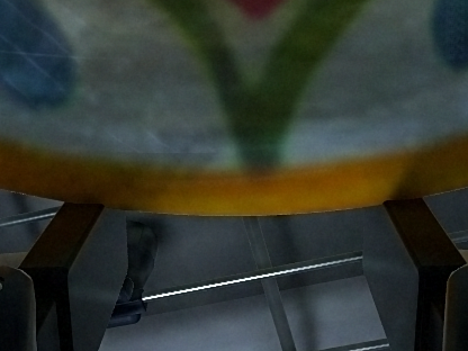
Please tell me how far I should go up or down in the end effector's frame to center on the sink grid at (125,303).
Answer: 1.0 inches down
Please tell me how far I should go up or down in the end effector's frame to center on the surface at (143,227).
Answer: 0.7 inches down
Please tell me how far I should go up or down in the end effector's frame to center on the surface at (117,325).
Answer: 1.2 inches down
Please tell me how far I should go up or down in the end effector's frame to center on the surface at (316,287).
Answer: 1.5 inches down
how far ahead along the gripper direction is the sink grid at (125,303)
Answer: 0.3 inches
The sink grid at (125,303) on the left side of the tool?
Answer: yep
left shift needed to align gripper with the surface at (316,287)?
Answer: nope
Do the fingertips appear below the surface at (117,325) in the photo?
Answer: nope
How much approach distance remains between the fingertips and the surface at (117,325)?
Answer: 0.3 inches
